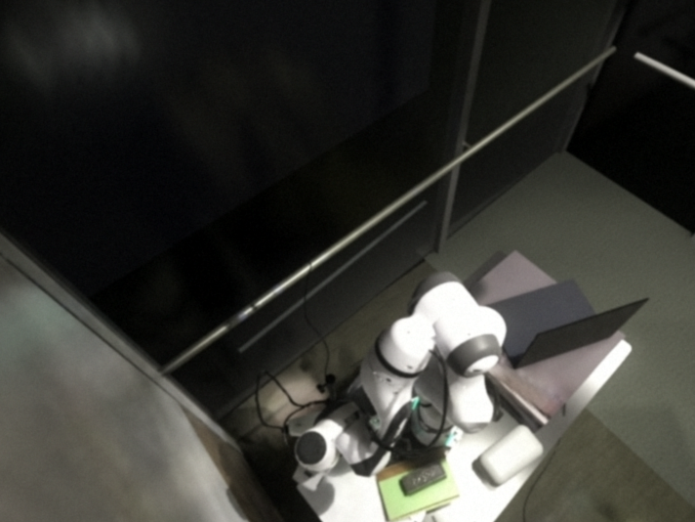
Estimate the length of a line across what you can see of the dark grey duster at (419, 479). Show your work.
True size ~ 12.7 cm
Endpoints: (404, 487), (444, 468)
Apparent size = sqrt((444 - 404)**2 + (487 - 468)**2) = 44 px
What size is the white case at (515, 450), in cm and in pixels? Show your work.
True size ~ 19.5 cm
Endpoints: (483, 475), (534, 436)
Apparent size = sqrt((534 - 483)**2 + (475 - 436)**2) = 64 px
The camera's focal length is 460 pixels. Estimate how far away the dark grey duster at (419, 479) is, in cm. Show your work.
Depth = focal length * true size / apparent size = 460 * 12.7 / 44 = 132.8 cm
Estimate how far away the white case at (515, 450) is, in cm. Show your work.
Depth = focal length * true size / apparent size = 460 * 19.5 / 64 = 140.2 cm
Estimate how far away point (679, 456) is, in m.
2.242
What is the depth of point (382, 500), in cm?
133.6
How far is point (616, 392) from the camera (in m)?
2.419
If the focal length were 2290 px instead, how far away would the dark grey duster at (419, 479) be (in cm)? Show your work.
Depth = focal length * true size / apparent size = 2290 * 12.7 / 44 = 661.0 cm
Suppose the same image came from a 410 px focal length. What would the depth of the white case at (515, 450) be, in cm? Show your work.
Depth = focal length * true size / apparent size = 410 * 19.5 / 64 = 124.9 cm
